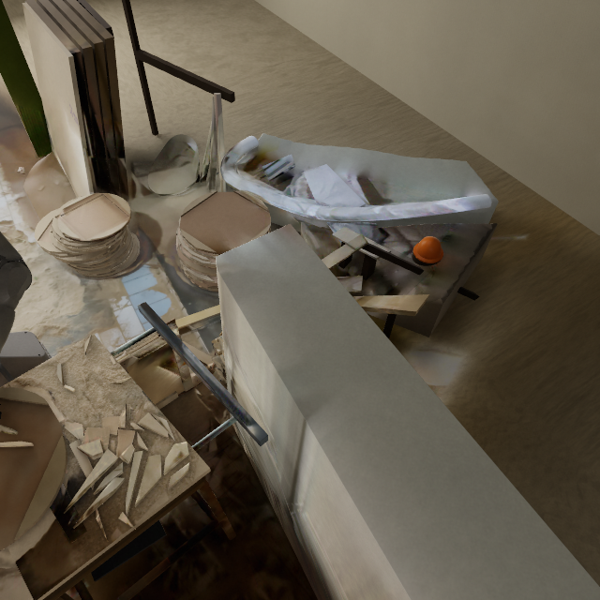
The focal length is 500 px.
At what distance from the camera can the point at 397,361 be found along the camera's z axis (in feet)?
5.259

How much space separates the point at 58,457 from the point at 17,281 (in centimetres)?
63.0

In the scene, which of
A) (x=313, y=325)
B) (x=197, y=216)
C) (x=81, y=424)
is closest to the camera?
(x=313, y=325)

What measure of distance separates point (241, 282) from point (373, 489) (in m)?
0.835

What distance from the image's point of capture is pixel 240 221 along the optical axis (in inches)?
129.45

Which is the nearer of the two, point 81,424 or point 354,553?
point 354,553

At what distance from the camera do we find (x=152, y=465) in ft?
5.718

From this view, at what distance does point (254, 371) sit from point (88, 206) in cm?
211.6

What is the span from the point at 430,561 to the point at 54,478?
125.2 cm

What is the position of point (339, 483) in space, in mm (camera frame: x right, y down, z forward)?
(110, 507, 1373)

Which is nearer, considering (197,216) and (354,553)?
(354,553)

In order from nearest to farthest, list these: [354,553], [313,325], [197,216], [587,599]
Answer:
[587,599] < [354,553] < [313,325] < [197,216]

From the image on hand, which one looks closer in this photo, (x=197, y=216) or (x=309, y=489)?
(x=309, y=489)

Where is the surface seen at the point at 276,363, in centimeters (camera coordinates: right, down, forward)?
(-7.6, 20.2, 158.5)

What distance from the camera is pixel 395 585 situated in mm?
1251

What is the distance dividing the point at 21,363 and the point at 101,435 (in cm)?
100.5

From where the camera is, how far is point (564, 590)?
3.974 ft

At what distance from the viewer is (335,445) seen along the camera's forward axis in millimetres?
1421

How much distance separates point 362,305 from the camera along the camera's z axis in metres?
2.923

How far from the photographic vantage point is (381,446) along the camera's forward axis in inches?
56.04

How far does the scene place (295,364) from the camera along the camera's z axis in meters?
1.585

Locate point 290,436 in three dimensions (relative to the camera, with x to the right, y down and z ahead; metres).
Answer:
(-0.033, 0.464, 1.689)

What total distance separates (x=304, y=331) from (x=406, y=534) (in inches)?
26.87
